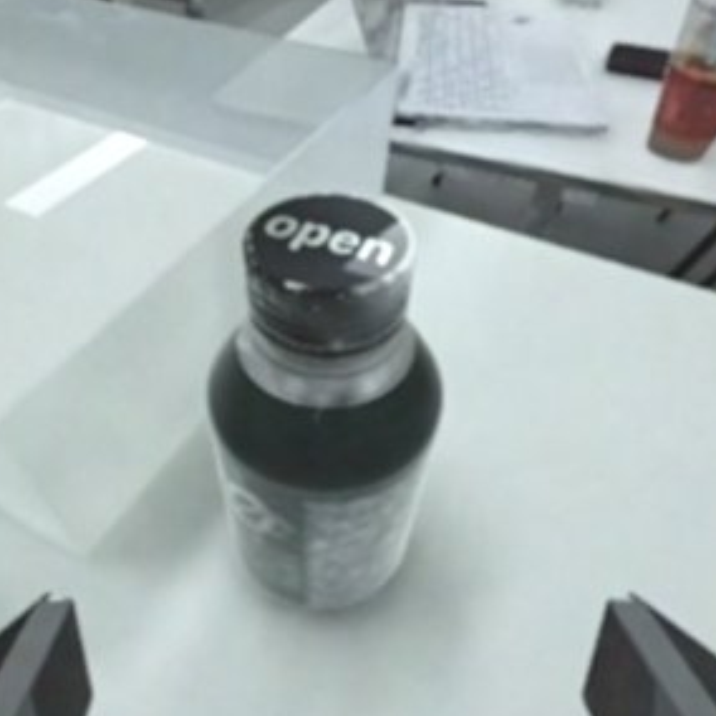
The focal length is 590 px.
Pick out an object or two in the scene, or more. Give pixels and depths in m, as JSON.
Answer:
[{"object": "dark bottle", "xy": [346, 508], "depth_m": 0.148}, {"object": "laptop", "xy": [450, 54], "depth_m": 0.794}, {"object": "iced tea", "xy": [712, 64], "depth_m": 0.578}]

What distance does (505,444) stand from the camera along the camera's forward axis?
260mm

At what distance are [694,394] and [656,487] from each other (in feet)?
0.20

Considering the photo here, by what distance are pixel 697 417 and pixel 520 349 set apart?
0.08 meters

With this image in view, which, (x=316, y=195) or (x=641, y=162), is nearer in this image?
(x=316, y=195)

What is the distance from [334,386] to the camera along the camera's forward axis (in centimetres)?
13.3

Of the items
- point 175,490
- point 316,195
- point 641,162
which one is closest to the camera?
point 316,195

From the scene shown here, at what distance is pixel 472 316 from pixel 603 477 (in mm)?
104

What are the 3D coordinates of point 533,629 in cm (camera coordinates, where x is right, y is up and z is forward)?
(5.9, -9.5, 20.7)

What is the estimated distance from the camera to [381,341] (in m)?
0.13

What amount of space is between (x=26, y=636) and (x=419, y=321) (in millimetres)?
242

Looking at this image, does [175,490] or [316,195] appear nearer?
[316,195]

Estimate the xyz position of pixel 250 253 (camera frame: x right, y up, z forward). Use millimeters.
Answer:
(-23, 21, 121)

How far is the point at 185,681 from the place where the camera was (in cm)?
18.4

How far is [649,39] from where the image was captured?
0.89 m

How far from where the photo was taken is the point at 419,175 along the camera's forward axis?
75.82 inches

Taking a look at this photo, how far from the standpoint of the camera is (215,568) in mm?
211

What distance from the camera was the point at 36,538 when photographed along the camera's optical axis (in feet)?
0.70
